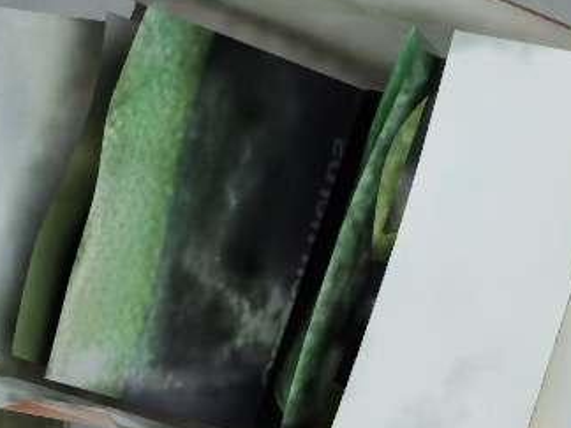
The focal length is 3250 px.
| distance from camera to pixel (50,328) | 54.5 centimetres. |
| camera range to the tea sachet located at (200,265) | 53.9 centimetres. |
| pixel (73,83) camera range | 55.2 centimetres. |
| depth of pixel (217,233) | 53.9 centimetres. |
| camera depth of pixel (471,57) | 43.1 centimetres. |
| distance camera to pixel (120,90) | 52.0 centimetres. |
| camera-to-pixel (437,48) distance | 50.8 centimetres. |
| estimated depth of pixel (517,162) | 43.5 centimetres. |
